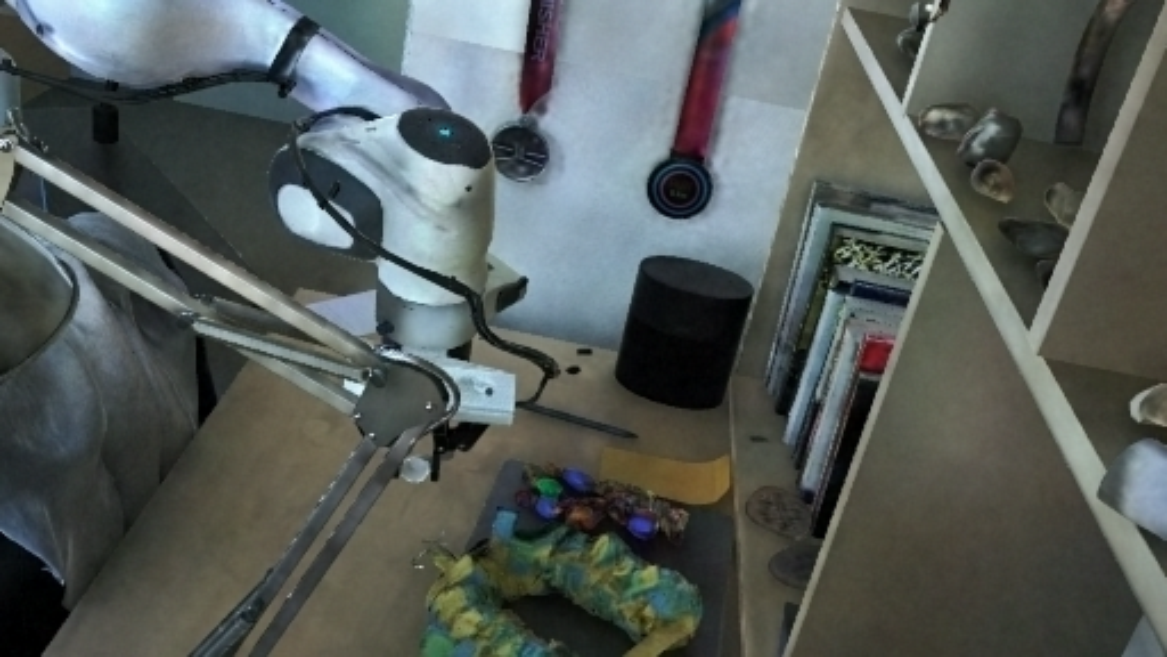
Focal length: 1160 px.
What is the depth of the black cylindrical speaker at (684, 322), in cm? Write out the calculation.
Real size ~ 17.6 cm
Endpoints: (665, 403), (700, 262)
Size in pixels = sqrt((700 - 665)**2 + (403 - 262)**2) = 145 px
Depth = focal length * real size / size in pixels = 1160 * 17.6 / 145 = 140.8 cm
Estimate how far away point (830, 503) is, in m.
1.175
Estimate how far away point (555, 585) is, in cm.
102.5
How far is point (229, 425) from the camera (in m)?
1.211
